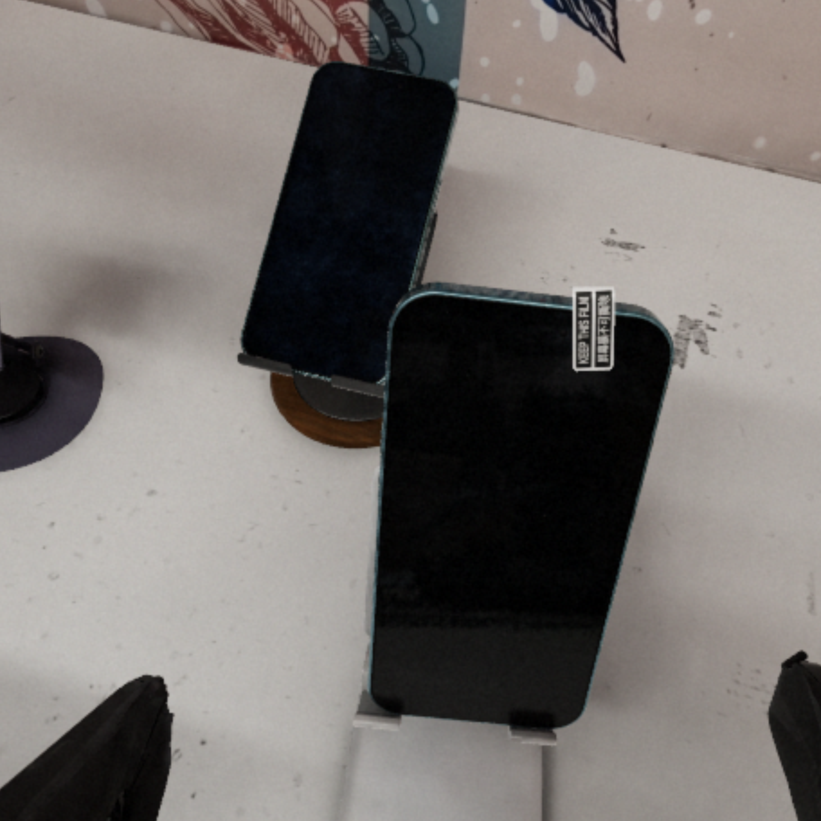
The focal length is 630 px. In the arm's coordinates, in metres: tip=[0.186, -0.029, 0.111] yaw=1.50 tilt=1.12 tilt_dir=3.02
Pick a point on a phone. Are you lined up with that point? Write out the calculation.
Phone: pixel (559, 451)
Going straight down, the gripper lands at: (431, 796)
Offset right in the picture ≈ 0.027 m
Offset up in the picture ≈ 0.065 m
Picture right, in the arm's axes = (cos(yaw), sin(yaw)) = (cos(1.50), sin(1.50)) = (0.071, 0.997)
Picture up, in the arm's axes = (-sin(yaw), cos(yaw)) = (-0.997, 0.071)
Move = offset right × picture right + offset up × picture up = 0.027 × (0.071, 0.997) + 0.065 × (-0.997, 0.071) = (-0.063, 0.032) m
New position = tip + move = (0.186, -0.029) + (-0.063, 0.032) = (0.123, 0.003) m
Distance to move = √((-0.063)² + 0.032²) = 0.071 m
Lined up (within 0.02 m)? 0.071 ≥ 0.02, so no
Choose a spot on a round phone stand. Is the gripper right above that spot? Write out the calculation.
Round phone stand: pixel (359, 402)
Going straight down, the gripper lands at: (431, 796)
Offset right in the picture ≈ -0.042 m
Offset up in the picture ≈ 0.169 m
Picture right, in the arm's axes = (cos(yaw), sin(yaw)) = (cos(1.50), sin(1.50)) = (0.071, 0.997)
Picture up, in the arm's axes = (-sin(yaw), cos(yaw)) = (-0.997, 0.071)
Move = offset right × picture right + offset up × picture up = -0.042 × (0.071, 0.997) + 0.169 × (-0.997, 0.071) = (-0.171, -0.030) m
New position = tip + move = (0.186, -0.029) + (-0.171, -0.030) = (0.015, -0.059) m
Distance to move = √((-0.171)² + (-0.030)²) = 0.174 m
Lined up (within 0.02 m)? 0.174 ≥ 0.02, so no
